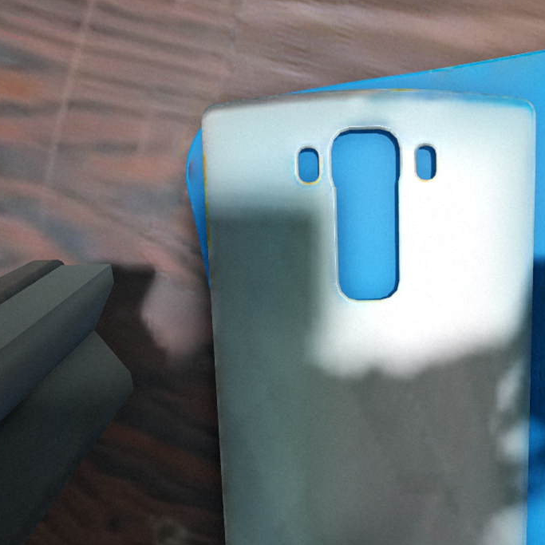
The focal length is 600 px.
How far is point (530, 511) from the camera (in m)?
0.140
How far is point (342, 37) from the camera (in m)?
0.126
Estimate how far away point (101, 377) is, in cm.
9.0
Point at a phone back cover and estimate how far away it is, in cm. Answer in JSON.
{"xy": [385, 416], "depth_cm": 13.0}
